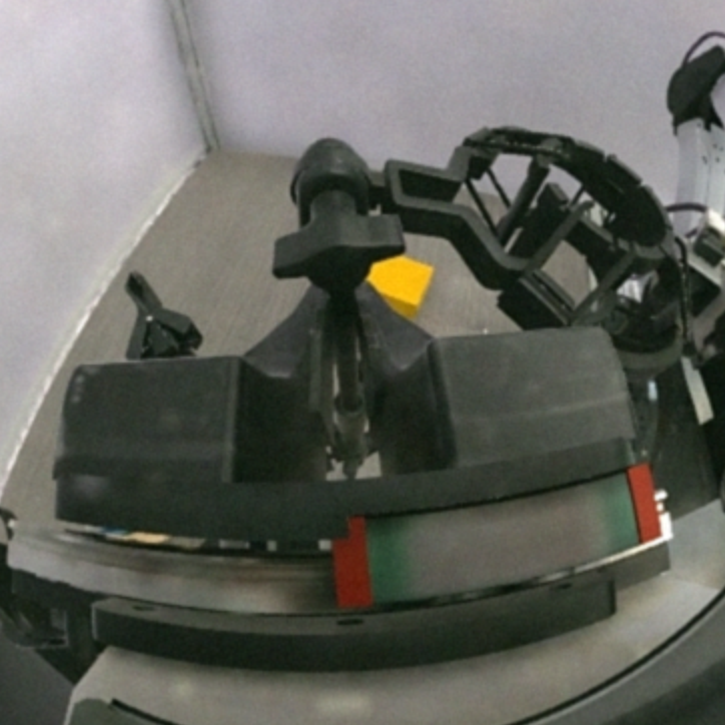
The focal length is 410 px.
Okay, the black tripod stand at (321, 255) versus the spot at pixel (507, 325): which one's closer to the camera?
black tripod stand at (321, 255)

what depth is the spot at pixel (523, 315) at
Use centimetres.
9.1

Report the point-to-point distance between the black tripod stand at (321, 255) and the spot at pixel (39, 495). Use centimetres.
54.5

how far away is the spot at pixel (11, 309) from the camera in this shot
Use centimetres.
38.6

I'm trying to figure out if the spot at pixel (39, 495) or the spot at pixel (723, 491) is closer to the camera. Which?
spot at pixel (723, 491)

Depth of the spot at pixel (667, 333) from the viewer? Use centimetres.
10.3

